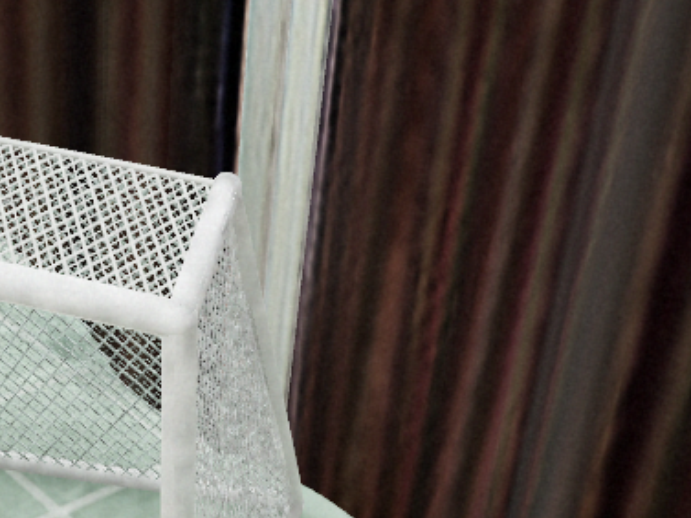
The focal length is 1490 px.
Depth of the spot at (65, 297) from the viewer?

8.6 inches

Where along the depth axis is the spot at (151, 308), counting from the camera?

8.6 inches

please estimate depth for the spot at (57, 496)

14.1 inches

